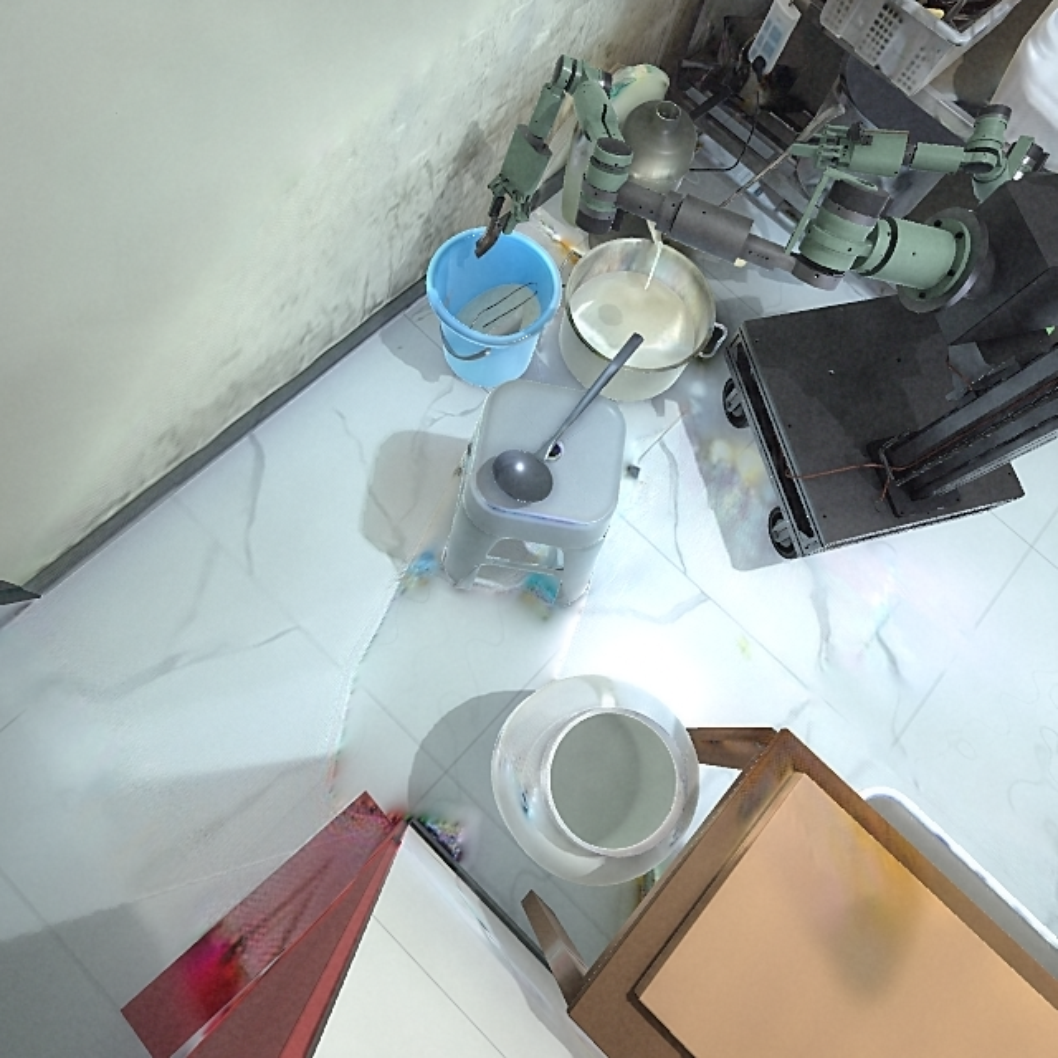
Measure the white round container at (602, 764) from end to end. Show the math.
Real size ≈ 37.7 cm
Edges: (520, 703), (671, 853)
Size in the image = √((671 − 520)² + (853 − 703)²) = 213 px
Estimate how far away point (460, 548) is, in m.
1.58
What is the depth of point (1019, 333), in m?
1.29
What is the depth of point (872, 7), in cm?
157.0
